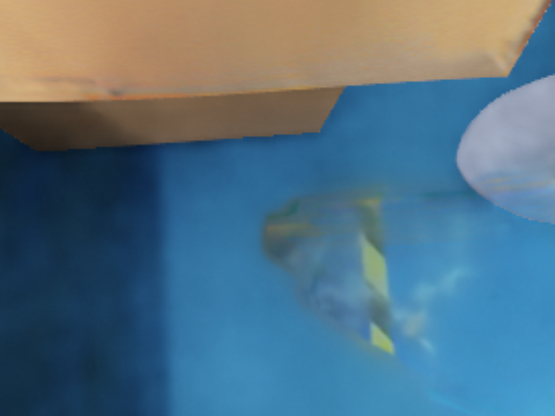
> Can you tell how far point column 164, row 33 is from the camera, in mm? Just the number.
335
> Depth estimate for point column 456, row 333, please. [mm] Just the number.
1019
> Is point column 76, row 229 less than 2000 mm from the camera? Reply YES or NO.
YES
> depth of point column 462, row 186
[mm] Just the number.
1056
> Which object has the greater depth, point column 105, row 412 or point column 135, row 58?
point column 105, row 412
